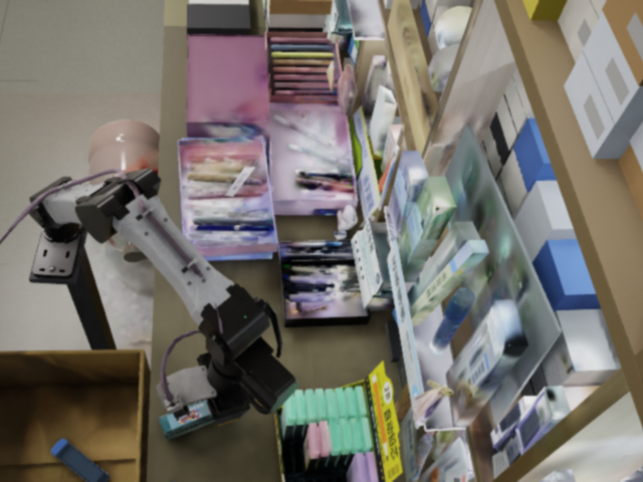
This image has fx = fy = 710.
**What is the depth value of point (x=328, y=146) in feet? Number only.**
4.8

**Find the distance between the pink box at (x=230, y=73) and the camera. Use feet. Number only.**
4.8

**Tell which is farther away: point (x=358, y=87) or point (x=68, y=457).**
point (x=358, y=87)

**what's the real distance the pink box at (x=230, y=73) to point (x=63, y=210)
Use feet. Number only.**
1.7

**Point (x=271, y=466) and point (x=638, y=266): which is further from the camera?**
point (x=271, y=466)

**Next, the distance between the dark pen tray at (x=334, y=314) and point (x=328, y=146). Use feet. Number only.**
1.2

**What is the depth value of the dark pen tray at (x=334, y=314) in feet? Number only.**
4.2

